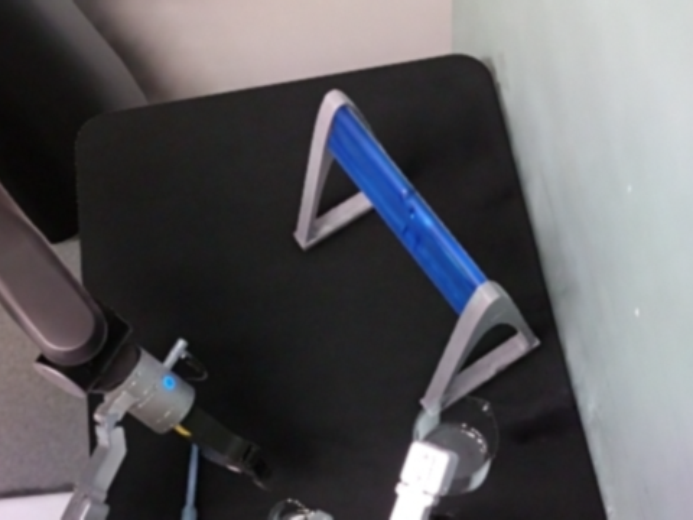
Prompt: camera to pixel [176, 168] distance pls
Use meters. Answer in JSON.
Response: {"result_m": 1.38}

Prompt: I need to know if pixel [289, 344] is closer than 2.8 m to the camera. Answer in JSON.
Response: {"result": true}

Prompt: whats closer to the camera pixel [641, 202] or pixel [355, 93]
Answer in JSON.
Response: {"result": "pixel [641, 202]"}

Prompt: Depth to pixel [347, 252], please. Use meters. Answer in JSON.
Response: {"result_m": 1.31}

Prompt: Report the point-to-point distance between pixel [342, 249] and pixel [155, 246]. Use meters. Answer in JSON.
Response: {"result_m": 0.25}

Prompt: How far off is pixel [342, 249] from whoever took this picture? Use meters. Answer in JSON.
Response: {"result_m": 1.31}

